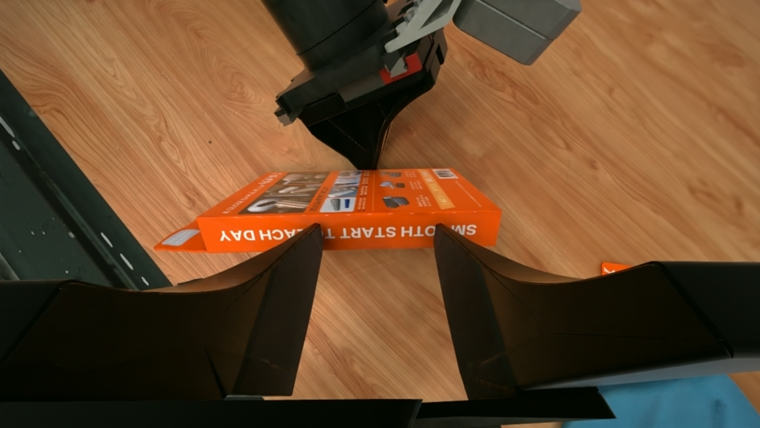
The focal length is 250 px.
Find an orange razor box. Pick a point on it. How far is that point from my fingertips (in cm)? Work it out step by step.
Where the fingertips would meet: at (373, 222), depth ≈ 13.9 cm
Orange razor box: at (342, 201), depth ≈ 15.8 cm
Ahead = object depth − fingertip depth = 15.8 − 13.9 = 1.9 cm
Right of the fingertips ≈ -2.0 cm
Down from the fingertips ≈ -1.2 cm
Straight-line distance = √(ahead² + right² + down²) = √(1.9² + (-2.0)² + (-1.2)²) = 3.0 cm
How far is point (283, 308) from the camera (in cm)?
9.5
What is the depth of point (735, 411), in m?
0.197
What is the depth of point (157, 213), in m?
0.241
